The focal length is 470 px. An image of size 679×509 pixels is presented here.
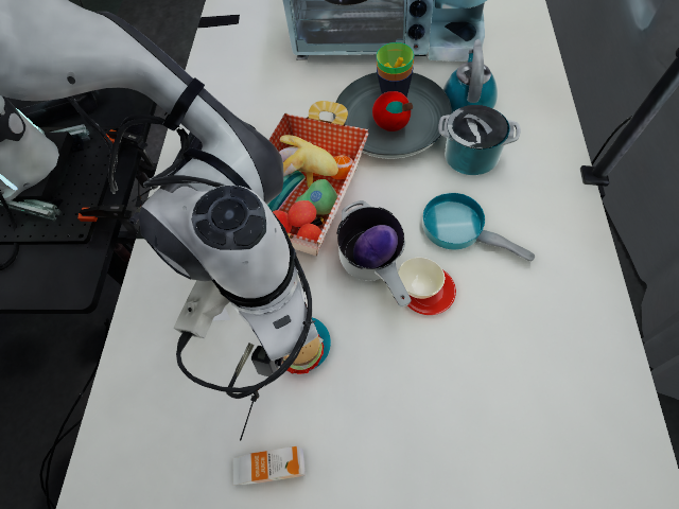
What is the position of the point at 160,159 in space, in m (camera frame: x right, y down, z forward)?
(-0.397, -0.211, 1.039)

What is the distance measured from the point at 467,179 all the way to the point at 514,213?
11.6cm

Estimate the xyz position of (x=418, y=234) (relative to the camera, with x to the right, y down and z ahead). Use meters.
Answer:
(0.150, -0.037, 0.888)

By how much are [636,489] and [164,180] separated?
73.9 cm

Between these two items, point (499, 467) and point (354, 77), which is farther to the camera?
point (354, 77)

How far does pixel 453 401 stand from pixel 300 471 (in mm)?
256

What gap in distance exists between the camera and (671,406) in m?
1.42

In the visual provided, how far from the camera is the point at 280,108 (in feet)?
3.56

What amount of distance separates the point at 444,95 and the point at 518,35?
308 millimetres

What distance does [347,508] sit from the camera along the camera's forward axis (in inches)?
26.55

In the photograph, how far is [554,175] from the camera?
3.048ft

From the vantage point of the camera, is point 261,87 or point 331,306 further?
point 261,87

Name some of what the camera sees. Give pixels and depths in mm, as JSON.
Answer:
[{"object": "cream round dish", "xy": [416, 278], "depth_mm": 836}, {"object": "dark pot lid", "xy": [480, 119], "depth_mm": 881}, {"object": "teal frying pan", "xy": [455, 229], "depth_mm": 885}, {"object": "teal kettle", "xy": [455, 93], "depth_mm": 989}, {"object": "toy juice carton", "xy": [245, 469], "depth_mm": 680}, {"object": "purple plush eggplant", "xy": [385, 239], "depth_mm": 797}]

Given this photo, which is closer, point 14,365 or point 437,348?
point 437,348

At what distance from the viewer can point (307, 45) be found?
1.10m

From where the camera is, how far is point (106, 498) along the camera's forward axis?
2.321 ft

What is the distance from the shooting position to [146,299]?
0.87 meters

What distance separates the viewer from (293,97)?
43.36 inches
